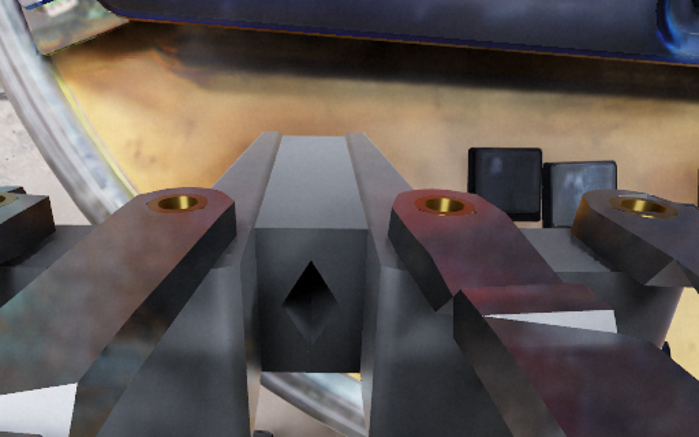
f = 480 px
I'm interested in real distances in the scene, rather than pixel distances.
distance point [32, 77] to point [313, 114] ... 6.5 cm
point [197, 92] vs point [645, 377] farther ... Point [197, 92]
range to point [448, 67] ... 12.2 cm
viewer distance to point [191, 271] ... 3.8 cm
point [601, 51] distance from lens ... 9.7 cm
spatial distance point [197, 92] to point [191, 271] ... 8.9 cm
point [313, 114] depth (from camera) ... 11.9 cm
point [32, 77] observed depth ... 10.6 cm
